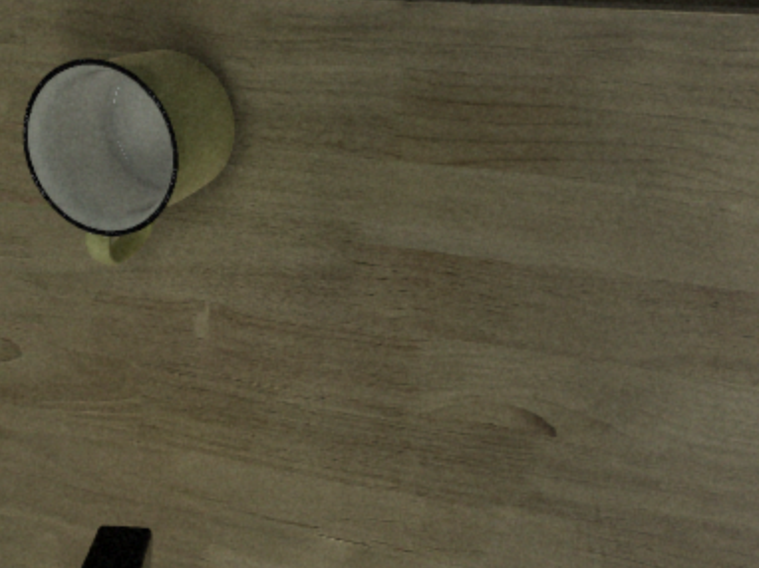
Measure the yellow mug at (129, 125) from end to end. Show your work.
True size ≈ 11.7 cm
Edge pixels: (48, 204), (198, 61)
Size in the image = √((198 - 48)² + (204 - 61)²) = 207 px
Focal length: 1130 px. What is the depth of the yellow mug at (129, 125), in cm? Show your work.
Distance from the camera = focal length · true size / size in the image = 1130 · 11.7 / 207 = 63.9 cm
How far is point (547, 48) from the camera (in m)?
0.58
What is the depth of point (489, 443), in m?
0.67
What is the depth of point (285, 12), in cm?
62.9
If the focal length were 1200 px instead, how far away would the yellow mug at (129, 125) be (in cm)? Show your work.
Distance from the camera = focal length · true size / size in the image = 1200 · 11.7 / 207 = 67.8 cm
